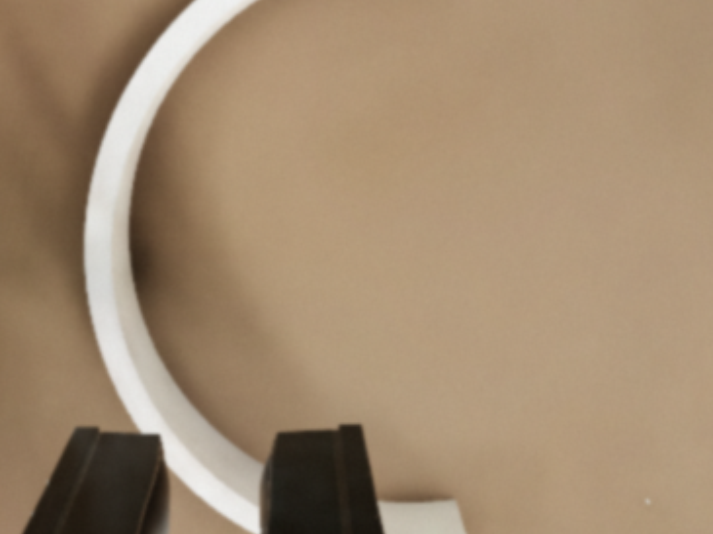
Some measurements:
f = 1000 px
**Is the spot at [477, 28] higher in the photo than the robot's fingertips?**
yes

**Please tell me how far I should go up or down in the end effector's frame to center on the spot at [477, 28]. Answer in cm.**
7.7 cm up

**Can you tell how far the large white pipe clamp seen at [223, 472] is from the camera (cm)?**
25.6 cm

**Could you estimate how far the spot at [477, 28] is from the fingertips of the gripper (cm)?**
13.7 cm

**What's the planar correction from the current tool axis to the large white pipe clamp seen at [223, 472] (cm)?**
0.5 cm left, 3.5 cm down

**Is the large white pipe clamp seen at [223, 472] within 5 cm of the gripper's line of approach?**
yes

